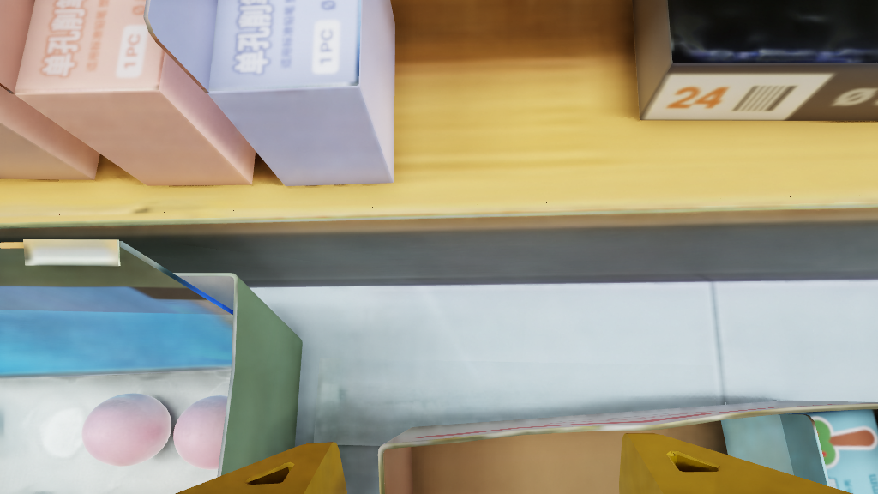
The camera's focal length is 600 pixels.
move to the spot at pixel (245,171) in tool frame - Left: 67 mm / up: 10 mm / forward: 99 mm.
the spot at pixel (856,258) lateral displacement from the jaws - Right: 161 mm.
the spot at pixel (21,238) left/right of gripper - Left.
